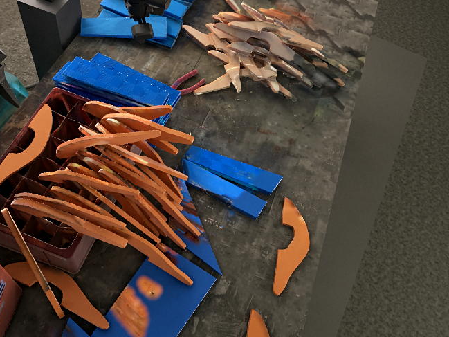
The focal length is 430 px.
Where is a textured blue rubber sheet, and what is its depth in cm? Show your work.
Location: (90, 75)
Edge pixels: (67, 67), (167, 101)
Apparent size = sqrt((167 - 67)^2 + (101 - 67)^2) = 106 px
Physical size: about 29.7 cm
Distance = focal length * physical size / apparent size = 430 * 29.7 / 106 = 120.5 cm
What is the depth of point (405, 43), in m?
2.571
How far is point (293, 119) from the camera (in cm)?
135.5
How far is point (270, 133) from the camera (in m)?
1.316
